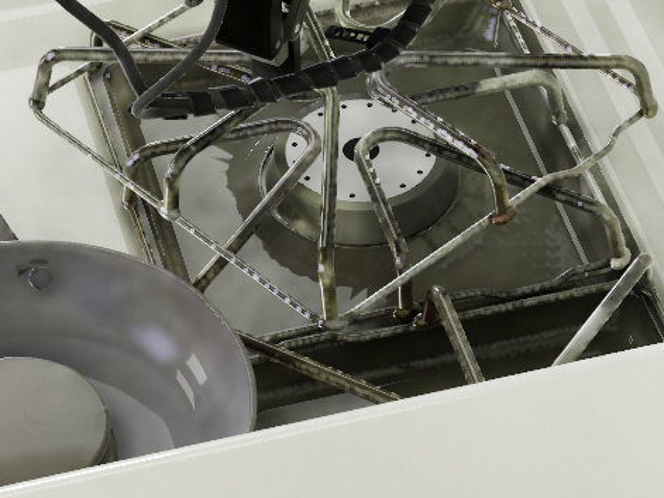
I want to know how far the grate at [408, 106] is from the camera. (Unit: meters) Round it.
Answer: 1.4
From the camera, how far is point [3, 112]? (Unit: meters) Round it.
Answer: 1.5
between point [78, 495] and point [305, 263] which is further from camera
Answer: point [305, 263]
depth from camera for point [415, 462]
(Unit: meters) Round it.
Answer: 0.9
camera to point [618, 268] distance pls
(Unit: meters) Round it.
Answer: 1.4
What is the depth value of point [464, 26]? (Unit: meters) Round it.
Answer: 1.5
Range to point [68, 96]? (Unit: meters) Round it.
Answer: 1.5
